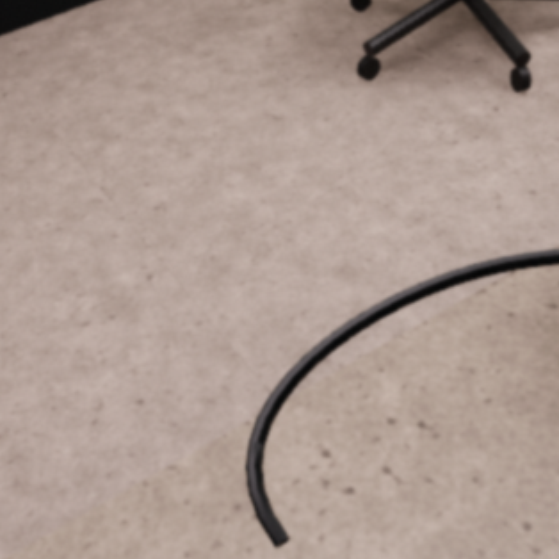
Is the surface at <24, 381> less than 0.8 m from the camera? (Y/N)
N.
How far do you reckon the surface at <529, 494> is from the surface at <410, 335>? Reply in plain English.
The segment joining the surface at <529, 494> and the surface at <410, 335> has a length of 0.36 m.
What's the distance from my viewpoint to the surface at <332, 499>? Reply in plain English.
The z-distance from the camera to the surface at <332, 499> is 1.15 m.
Has the surface at <410, 335> got more than 2.2 m of space between it and the camera? (Y/N)
N.
From this vantage point, how far off is the surface at <447, 228>? Reply in plain English.
The camera sees the surface at <447, 228> at a depth of 1.57 m.
